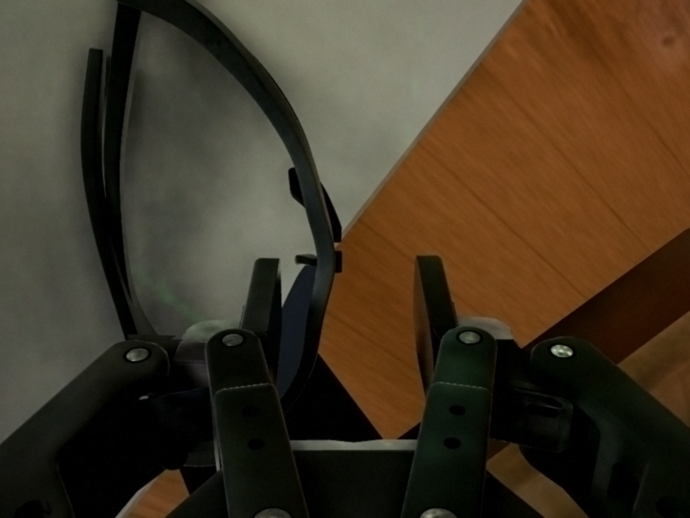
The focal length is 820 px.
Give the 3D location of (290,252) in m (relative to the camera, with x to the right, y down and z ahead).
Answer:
(-0.017, -0.002, 0.253)

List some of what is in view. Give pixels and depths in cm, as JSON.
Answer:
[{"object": "black sunglasses", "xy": [111, 239], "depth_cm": 21.2}]

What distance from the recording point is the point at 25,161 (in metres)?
0.206

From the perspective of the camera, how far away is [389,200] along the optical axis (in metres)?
1.155

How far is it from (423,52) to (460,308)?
3.562 ft

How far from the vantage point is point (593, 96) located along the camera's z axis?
123.4 centimetres

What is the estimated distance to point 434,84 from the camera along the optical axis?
251mm

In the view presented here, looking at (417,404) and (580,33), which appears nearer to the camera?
(580,33)

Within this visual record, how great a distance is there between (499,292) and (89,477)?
1215 mm

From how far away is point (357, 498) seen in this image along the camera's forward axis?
134mm

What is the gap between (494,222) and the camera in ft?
4.132

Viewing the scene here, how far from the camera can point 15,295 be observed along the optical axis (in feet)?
0.720

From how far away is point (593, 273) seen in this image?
4.624 ft

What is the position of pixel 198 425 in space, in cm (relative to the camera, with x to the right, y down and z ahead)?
(-3.1, 3.5, 17.2)

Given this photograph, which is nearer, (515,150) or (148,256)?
(148,256)

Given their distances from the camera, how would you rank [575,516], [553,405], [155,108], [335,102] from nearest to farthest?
[553,405] < [155,108] < [335,102] < [575,516]

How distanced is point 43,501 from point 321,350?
1096 millimetres

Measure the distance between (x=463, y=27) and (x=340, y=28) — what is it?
4.2 centimetres
